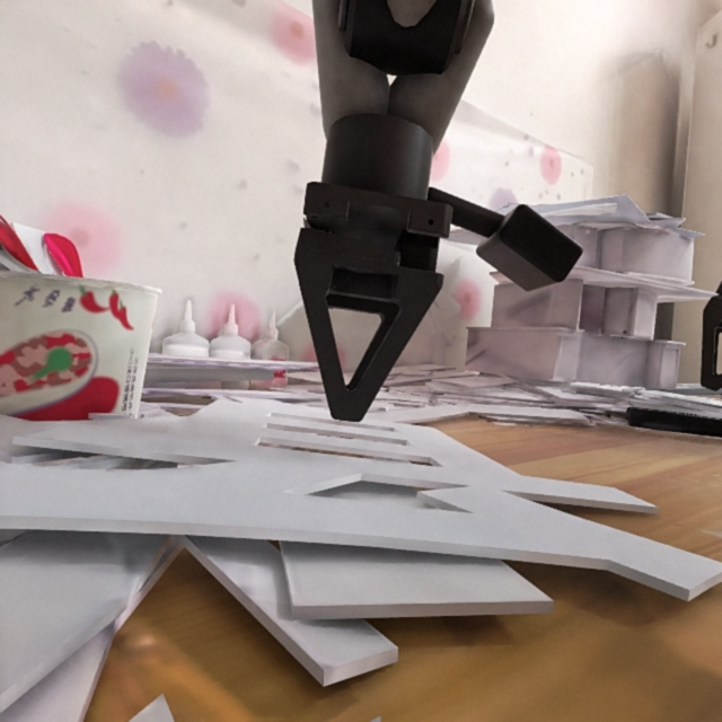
**Question:** Estimate how far from the lens the white foam board structure at [577, 348] is.
[1] 1063 mm
[2] 3315 mm
[3] 1877 mm
[4] 602 mm
**Answer:** [4] 602 mm

**Question:** Give the depth of the white box structure at [572, 307] relative to the camera.
[1] 592 mm
[2] 400 mm
[3] 270 mm
**Answer:** [1] 592 mm

**Question:** For my depth test, please say which of the white foam board character at [477, 501] and the spot at [309, 430] is the farther object.
[1] the white foam board character at [477, 501]
[2] the spot at [309, 430]
**Answer:** [2] the spot at [309, 430]

